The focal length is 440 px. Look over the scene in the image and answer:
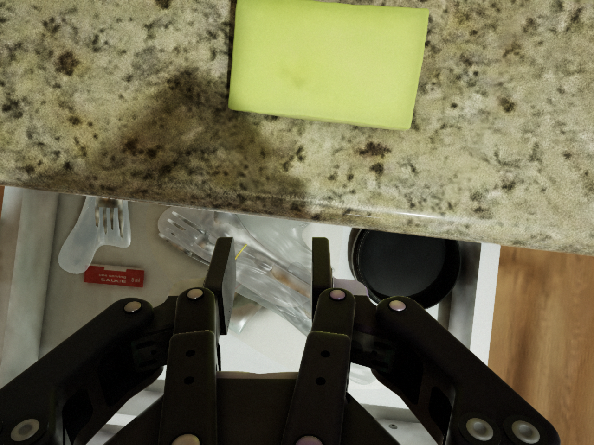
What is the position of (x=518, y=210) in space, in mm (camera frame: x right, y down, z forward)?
(145, -8, 286)

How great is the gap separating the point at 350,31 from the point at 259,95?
0.066 meters

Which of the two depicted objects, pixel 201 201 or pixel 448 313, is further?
pixel 448 313

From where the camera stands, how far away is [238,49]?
0.268m

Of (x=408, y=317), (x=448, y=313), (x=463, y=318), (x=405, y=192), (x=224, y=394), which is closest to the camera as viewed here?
(x=224, y=394)

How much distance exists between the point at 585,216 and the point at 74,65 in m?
0.351

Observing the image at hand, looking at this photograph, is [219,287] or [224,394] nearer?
[224,394]

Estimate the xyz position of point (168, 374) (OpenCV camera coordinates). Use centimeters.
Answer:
(-3.1, 3.7, 10.5)

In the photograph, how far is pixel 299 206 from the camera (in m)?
0.288

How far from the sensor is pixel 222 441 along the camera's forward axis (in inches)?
3.79

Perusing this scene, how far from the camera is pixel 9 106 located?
28.9 cm

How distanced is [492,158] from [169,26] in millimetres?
231

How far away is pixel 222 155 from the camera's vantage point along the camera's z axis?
0.287 meters

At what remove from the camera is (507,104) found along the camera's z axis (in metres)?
0.288

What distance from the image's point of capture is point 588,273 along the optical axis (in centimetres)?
113.0

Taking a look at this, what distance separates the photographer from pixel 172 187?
287 millimetres

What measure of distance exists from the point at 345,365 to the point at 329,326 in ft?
0.063
